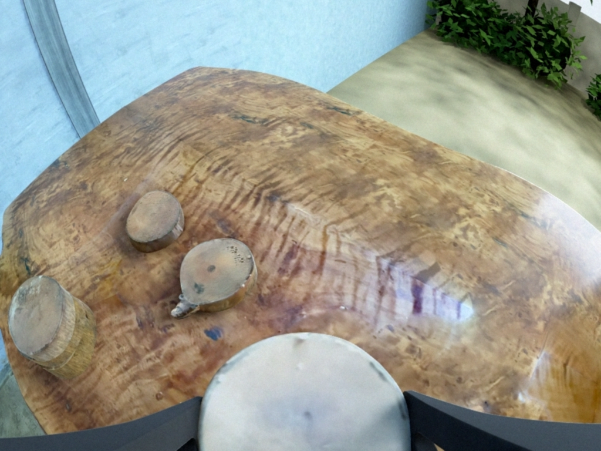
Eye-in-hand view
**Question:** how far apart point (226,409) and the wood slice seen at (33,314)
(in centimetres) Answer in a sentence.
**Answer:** Point (226,409) and the wood slice seen at (33,314) sit about 21.3 cm from each other.

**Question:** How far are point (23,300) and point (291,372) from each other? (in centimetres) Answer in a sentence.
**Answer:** The segment joining point (23,300) and point (291,372) has a length of 25.1 cm.

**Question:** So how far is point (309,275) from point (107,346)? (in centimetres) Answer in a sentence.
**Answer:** The 3D distance between point (309,275) and point (107,346) comes to 21.7 cm.

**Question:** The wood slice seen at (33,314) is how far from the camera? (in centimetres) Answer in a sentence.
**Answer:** In this image, the depth of the wood slice seen at (33,314) is roughly 15.6 cm.

